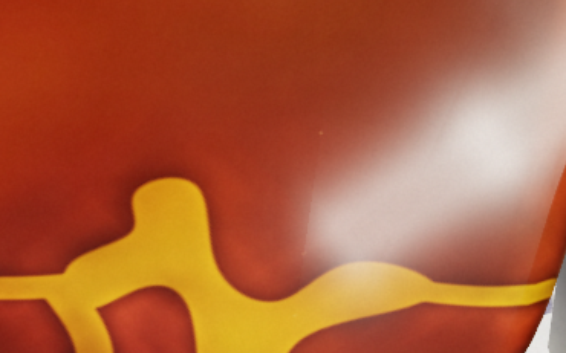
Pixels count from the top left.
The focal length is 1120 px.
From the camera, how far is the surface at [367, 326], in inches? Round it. 3 inches
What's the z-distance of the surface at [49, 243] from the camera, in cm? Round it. 7 centimeters
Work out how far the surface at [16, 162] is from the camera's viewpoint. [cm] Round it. 7 centimeters
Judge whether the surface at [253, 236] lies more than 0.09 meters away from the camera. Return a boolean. false
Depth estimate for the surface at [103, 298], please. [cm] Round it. 7 centimeters
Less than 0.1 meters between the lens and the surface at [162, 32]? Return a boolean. true
